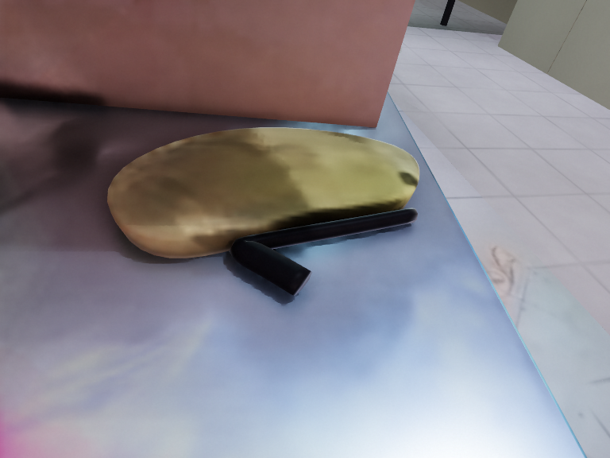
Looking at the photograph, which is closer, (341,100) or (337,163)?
(337,163)

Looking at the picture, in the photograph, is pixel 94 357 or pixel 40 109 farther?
pixel 40 109

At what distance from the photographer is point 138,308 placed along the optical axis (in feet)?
0.391

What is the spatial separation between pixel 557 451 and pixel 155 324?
0.380ft

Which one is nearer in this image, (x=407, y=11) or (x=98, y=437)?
(x=98, y=437)

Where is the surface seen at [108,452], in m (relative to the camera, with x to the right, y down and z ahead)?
(-0.045, 0.051, 0.089)

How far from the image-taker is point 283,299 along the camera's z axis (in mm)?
129

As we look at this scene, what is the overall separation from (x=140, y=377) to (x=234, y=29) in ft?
0.529

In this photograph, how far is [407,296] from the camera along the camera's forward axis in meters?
0.138

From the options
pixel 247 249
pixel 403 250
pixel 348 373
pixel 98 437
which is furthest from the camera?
pixel 403 250

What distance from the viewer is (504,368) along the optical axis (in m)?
0.121

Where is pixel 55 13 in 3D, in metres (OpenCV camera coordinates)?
(-0.113, -0.097, 0.178)

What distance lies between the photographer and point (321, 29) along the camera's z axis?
19.4 cm

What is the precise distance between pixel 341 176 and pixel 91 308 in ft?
0.339

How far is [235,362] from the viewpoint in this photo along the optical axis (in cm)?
11.0

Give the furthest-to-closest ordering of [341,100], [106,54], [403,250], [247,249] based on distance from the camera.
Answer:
[341,100]
[106,54]
[403,250]
[247,249]

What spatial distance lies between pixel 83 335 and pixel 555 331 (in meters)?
0.999

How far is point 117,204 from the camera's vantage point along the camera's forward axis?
13.7 cm

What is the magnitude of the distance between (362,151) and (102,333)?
13.0 centimetres

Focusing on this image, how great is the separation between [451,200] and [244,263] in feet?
3.867

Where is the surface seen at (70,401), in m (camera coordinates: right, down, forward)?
(-0.058, 0.042, 0.097)

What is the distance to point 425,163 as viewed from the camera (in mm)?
212

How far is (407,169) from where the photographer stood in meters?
0.181
